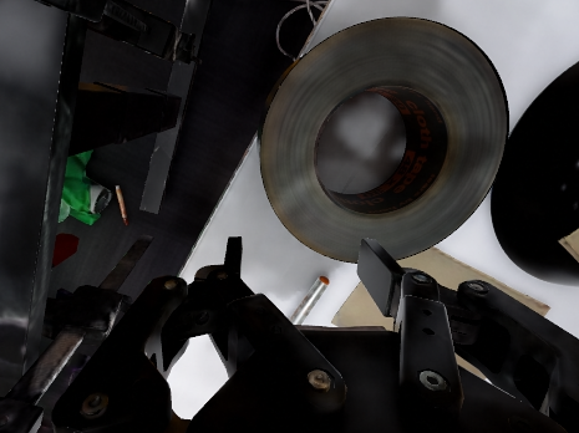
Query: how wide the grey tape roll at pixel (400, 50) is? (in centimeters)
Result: 14.7 centimeters
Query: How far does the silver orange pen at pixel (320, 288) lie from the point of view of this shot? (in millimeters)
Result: 257 millimeters
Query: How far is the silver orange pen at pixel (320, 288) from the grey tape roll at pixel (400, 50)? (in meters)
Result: 0.178 meters
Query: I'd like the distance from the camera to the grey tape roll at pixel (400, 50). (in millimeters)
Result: 169 millimeters
